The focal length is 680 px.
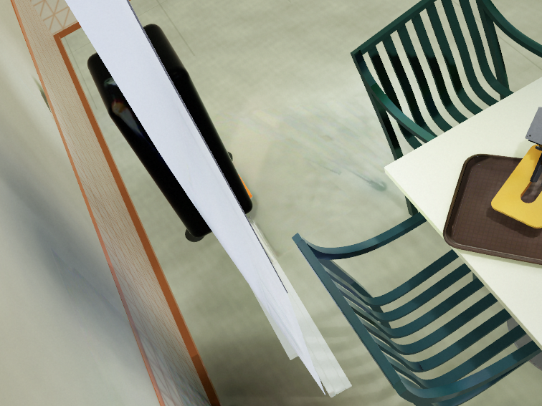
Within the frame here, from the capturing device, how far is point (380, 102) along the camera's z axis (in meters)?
2.255

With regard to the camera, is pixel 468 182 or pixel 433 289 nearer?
pixel 468 182

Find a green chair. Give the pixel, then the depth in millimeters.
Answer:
(487, 11), 2320 millimeters

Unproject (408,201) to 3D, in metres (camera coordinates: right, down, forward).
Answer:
(0.524, -0.005, 2.608)

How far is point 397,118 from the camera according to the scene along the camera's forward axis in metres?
2.222

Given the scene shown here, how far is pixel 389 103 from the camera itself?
2240 millimetres

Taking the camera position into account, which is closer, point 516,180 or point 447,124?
point 516,180

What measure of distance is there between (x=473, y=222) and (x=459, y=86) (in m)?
0.840

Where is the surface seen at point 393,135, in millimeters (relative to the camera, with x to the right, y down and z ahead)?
(429, -235, 2382)

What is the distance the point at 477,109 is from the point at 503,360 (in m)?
1.053

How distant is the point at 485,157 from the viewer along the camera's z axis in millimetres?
1839

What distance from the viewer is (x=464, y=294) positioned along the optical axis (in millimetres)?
2016

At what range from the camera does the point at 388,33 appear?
2.210m

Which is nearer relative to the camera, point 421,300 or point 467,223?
point 467,223

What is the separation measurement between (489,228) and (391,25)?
2.684 feet

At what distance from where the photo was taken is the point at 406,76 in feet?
7.611

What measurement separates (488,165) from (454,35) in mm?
691

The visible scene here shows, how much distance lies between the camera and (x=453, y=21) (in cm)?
231.7
